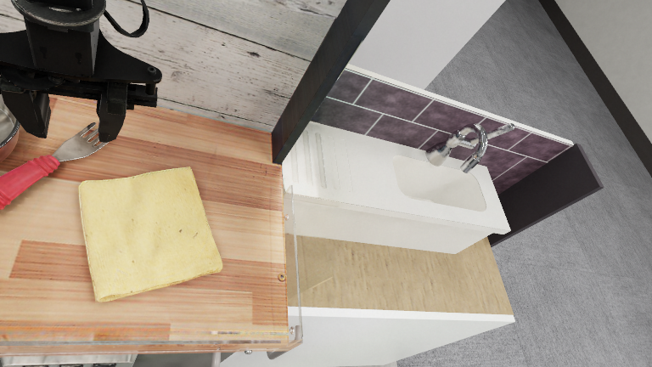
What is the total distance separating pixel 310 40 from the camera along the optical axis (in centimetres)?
38.5

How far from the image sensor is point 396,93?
512 mm

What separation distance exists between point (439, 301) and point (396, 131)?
282 millimetres

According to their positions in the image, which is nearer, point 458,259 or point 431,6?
point 458,259

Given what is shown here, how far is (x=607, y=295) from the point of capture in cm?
165.1

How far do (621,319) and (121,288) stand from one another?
192.2cm

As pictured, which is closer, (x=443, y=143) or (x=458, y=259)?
(x=443, y=143)

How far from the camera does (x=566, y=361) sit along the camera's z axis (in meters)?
1.337

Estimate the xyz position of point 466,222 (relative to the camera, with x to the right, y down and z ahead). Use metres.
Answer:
(0.204, 0.056, 0.576)

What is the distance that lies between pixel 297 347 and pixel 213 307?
15.28 inches

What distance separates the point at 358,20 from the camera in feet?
1.064

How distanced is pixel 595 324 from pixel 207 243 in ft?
5.497

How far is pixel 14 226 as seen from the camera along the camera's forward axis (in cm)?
31.7

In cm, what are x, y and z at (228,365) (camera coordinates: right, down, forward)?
(-19.1, 35.7, 78.0)

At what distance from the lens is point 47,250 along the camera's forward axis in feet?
1.047

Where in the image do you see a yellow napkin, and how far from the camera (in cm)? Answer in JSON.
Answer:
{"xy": [130, 239], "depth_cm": 34.7}

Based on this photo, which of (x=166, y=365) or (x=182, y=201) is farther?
(x=166, y=365)

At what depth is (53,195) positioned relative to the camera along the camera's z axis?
1.123ft
